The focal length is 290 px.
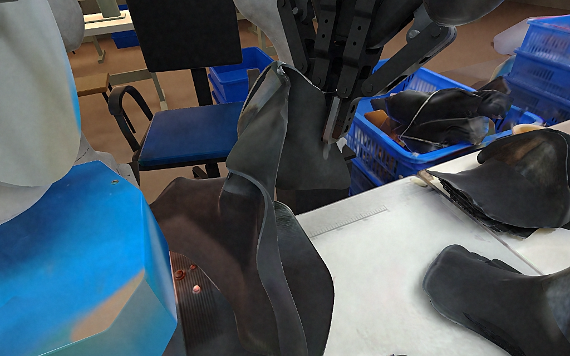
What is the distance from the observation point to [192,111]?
1.304 metres

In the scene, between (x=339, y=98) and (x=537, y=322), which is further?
(x=537, y=322)

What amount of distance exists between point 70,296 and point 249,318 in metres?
0.091

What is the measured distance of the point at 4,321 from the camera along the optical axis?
4.12 inches

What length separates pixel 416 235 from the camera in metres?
0.482

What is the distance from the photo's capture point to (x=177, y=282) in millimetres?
240

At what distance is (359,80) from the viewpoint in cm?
20.2

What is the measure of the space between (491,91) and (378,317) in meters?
0.645

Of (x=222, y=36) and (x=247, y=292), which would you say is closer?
(x=247, y=292)

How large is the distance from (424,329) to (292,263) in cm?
24.1

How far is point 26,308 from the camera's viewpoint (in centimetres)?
10.8

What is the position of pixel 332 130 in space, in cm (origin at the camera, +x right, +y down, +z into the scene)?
(3.7, -3.6, 22.6)

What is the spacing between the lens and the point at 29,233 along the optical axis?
0.137 m

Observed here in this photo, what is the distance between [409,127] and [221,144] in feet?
2.152

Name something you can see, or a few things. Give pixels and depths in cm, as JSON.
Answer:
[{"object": "blue office chair", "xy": [201, 129], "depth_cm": 117.8}, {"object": "crate", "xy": [544, 75], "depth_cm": 143.5}]

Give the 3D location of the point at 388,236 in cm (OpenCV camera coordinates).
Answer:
(17.2, 9.7, 48.3)

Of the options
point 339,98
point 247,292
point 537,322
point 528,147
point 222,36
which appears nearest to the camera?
point 247,292

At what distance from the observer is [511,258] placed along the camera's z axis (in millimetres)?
439
